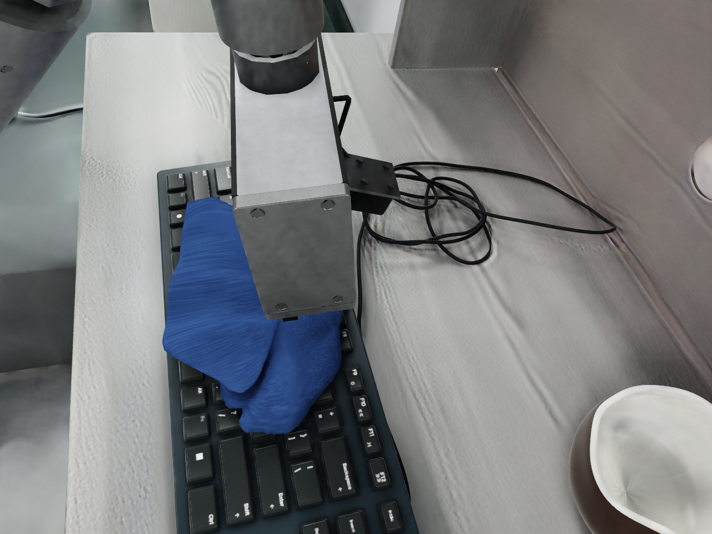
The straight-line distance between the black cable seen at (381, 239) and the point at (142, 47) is 36 cm.
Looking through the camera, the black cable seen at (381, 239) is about 46 cm away.
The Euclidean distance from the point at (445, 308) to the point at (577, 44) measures 32 cm.
